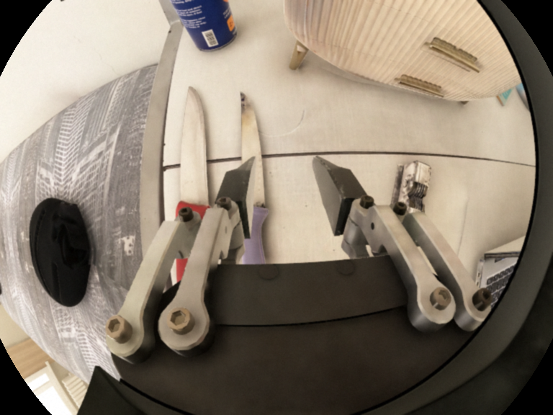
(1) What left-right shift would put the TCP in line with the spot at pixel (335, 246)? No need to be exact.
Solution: In the left-right direction, the spot at pixel (335, 246) is displaced from the claw by 5 centimeters right.
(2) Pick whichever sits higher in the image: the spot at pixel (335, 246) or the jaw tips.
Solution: In the image, the jaw tips appear higher than the spot at pixel (335, 246).
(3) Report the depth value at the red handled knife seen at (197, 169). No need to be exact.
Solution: The red handled knife seen at (197, 169) has a depth from the camera of 20 centimeters.
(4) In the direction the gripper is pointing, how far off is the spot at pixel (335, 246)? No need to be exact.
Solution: Along the tool axis, the spot at pixel (335, 246) sits beyond the tool tip by 1 centimeter.
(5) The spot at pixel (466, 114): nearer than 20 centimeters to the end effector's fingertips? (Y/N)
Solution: N
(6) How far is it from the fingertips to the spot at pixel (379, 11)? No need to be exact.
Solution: The gap between the jaw tips and the spot at pixel (379, 11) is about 12 centimeters.
